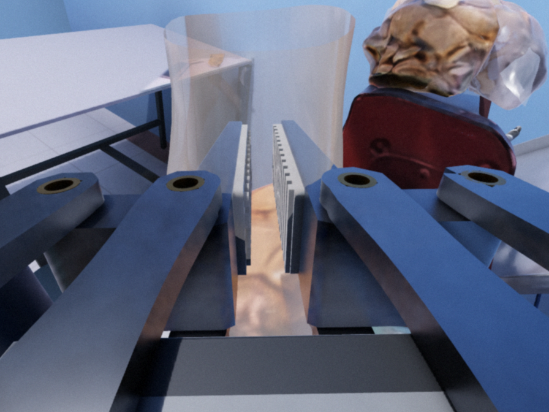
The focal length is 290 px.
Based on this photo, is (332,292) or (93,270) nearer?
(93,270)

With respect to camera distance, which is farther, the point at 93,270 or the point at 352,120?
the point at 352,120

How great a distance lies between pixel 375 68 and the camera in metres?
0.39

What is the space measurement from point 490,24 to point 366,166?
188mm

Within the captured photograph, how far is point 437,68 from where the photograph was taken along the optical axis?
33.6 centimetres

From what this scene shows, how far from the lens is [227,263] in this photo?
0.156 ft

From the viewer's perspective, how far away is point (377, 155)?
39.2 centimetres

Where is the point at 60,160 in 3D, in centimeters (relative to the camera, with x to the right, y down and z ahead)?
(-107.0, -22.6, 135.0)

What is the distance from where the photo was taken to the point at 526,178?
2.136 feet

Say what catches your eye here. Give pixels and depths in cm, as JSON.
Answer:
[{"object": "big snack bag", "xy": [444, 64], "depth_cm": 32.7}]

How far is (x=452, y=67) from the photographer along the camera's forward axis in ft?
1.06

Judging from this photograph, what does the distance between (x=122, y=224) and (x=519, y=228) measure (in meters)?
0.05

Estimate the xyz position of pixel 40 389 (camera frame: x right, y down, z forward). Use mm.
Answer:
(-15, 12, 18)

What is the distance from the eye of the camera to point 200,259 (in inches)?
1.79

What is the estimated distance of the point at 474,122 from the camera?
1.062 feet

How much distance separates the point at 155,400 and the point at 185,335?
0.03m

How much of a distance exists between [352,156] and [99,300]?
412 millimetres
